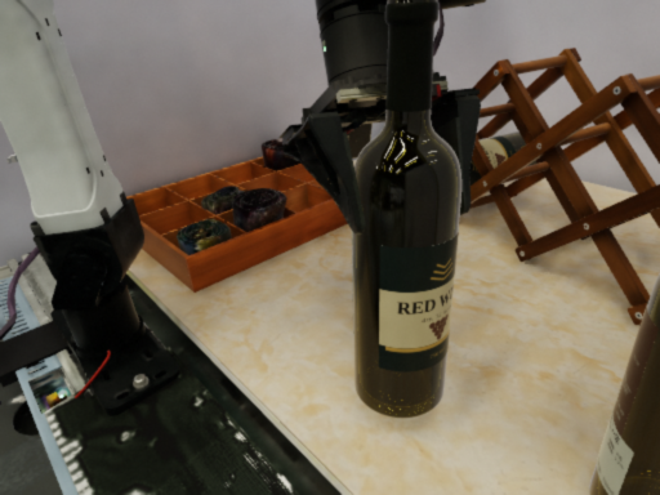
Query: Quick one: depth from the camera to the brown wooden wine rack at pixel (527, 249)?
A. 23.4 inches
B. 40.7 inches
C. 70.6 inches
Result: A. 23.4 inches
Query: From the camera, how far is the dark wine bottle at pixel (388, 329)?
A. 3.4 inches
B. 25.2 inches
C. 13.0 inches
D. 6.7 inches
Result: C. 13.0 inches
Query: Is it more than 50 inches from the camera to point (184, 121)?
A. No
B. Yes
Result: A. No
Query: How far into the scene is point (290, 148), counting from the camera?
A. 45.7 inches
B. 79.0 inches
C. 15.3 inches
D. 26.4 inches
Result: C. 15.3 inches
